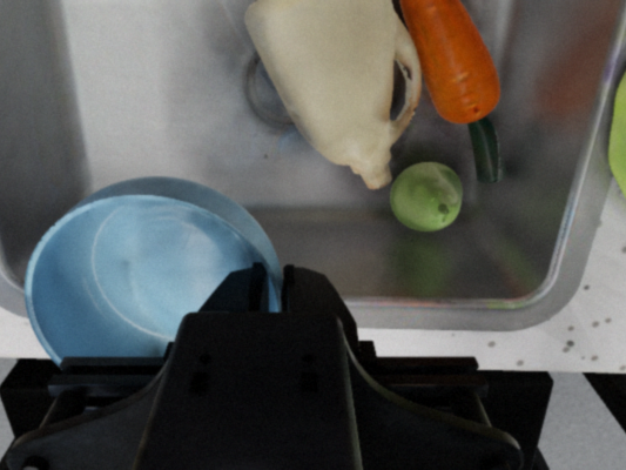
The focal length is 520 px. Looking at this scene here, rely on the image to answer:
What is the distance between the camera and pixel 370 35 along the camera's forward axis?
0.692 feet

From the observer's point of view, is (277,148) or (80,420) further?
(277,148)

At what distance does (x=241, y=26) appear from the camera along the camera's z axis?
0.24 m

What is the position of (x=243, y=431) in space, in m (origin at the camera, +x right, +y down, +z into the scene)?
(-0.009, 0.025, 0.067)

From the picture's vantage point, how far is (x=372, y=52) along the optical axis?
214 millimetres

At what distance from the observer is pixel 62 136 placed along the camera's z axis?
0.815 ft

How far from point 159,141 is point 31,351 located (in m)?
0.12

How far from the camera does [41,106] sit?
0.23m

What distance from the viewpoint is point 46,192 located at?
239mm

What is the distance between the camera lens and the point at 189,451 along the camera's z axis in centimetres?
6.4

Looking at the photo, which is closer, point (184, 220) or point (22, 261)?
point (184, 220)

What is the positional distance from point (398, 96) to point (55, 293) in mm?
176

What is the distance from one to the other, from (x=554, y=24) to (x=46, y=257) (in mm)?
206

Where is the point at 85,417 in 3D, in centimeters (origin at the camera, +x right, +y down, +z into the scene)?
(-4.4, 3.5, 10.0)

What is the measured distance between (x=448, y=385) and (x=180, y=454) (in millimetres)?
74

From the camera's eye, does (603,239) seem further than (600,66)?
Yes

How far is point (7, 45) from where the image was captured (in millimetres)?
205
